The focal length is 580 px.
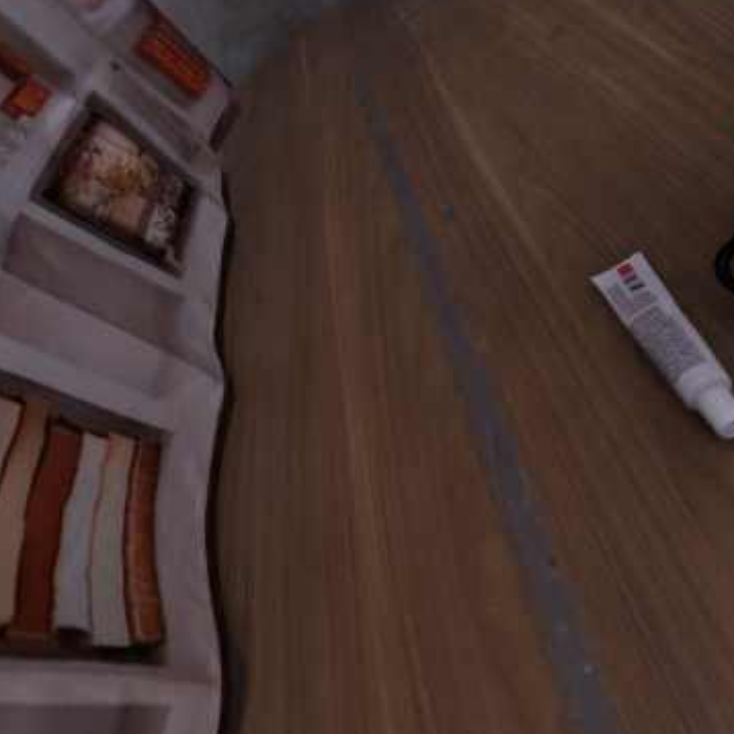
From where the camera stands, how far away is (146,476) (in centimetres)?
44.5

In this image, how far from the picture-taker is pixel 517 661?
1.015 feet

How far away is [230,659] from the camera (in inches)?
16.56

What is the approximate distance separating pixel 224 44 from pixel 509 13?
0.57 m

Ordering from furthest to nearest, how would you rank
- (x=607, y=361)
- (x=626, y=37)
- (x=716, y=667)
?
(x=626, y=37) > (x=607, y=361) > (x=716, y=667)

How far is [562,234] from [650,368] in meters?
0.12

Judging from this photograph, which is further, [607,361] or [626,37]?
[626,37]

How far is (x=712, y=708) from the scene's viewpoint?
0.833 feet

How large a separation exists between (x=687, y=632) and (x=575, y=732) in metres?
0.06

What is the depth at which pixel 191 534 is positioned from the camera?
0.45 metres

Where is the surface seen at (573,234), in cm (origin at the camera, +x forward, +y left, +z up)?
(38.2, -14.9, 9.7)

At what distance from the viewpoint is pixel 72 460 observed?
408mm

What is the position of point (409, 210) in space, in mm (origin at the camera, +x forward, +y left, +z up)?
(508, -43, 150)

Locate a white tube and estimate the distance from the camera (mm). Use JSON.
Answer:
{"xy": [665, 324], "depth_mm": 296}

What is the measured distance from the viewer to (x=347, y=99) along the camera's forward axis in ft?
2.26

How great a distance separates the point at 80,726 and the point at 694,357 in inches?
12.75

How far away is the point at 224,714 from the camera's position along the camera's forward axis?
40.7 centimetres
